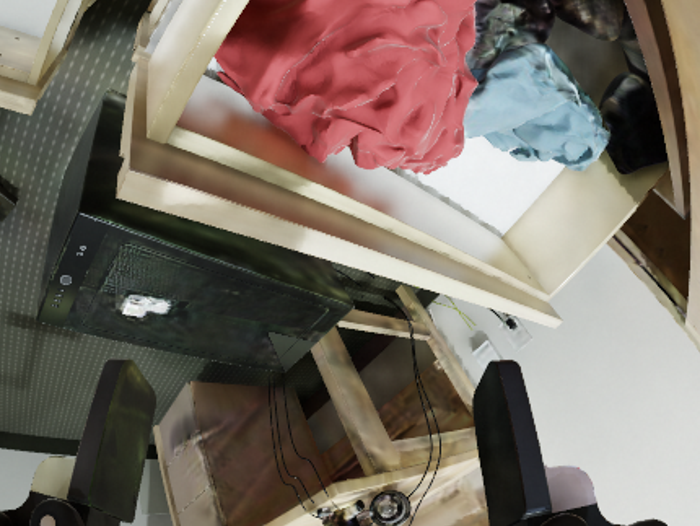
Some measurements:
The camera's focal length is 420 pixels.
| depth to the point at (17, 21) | 353 millimetres |
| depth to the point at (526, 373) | 1347 millimetres |
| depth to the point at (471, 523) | 1236 millimetres |
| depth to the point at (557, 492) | 69 millimetres |
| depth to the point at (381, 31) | 228 millimetres |
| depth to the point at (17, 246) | 863 millimetres |
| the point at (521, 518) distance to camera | 66 millimetres |
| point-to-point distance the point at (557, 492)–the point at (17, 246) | 1231 millimetres |
